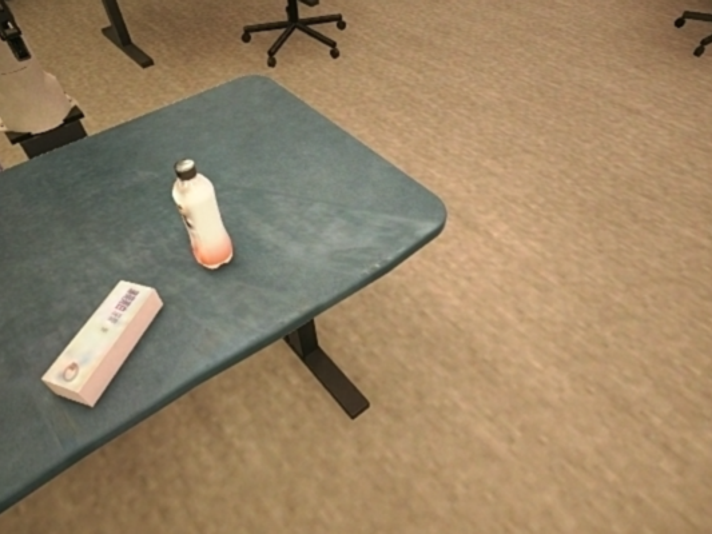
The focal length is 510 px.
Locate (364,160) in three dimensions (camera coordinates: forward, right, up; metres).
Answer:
(1.098, 0.016, 0.230)

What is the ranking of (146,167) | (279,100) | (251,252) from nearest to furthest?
(251,252)
(146,167)
(279,100)

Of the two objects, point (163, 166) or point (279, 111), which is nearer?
point (163, 166)

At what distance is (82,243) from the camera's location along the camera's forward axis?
0.962 m

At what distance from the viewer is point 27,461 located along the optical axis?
2.276ft

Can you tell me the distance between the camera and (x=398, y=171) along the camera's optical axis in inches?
42.14

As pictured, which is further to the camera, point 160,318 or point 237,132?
point 237,132

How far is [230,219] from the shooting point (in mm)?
991

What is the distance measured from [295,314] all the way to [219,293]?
14.3 cm

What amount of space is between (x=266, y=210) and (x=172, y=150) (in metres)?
0.312

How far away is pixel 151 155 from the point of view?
3.726 feet

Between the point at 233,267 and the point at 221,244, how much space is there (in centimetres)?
5.8

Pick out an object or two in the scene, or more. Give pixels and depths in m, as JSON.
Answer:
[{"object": "drink bottle", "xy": [209, 240], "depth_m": 0.849}]

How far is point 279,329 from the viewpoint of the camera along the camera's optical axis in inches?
32.41

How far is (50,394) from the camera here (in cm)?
75.8

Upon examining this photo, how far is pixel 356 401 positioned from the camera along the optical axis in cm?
150.8

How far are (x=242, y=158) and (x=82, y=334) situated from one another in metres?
0.511

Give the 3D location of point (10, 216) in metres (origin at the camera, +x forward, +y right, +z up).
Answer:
(1.018, -0.689, 0.100)
